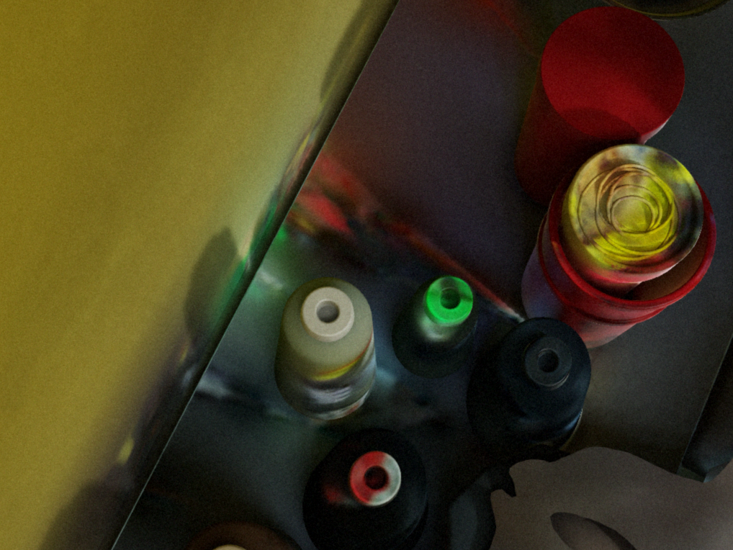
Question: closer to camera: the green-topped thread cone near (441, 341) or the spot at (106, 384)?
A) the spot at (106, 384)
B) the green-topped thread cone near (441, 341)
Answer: A

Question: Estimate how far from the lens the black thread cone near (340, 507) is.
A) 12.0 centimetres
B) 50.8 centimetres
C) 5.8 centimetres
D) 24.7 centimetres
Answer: B

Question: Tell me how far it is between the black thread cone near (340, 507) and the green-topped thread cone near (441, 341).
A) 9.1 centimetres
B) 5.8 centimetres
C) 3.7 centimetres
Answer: A

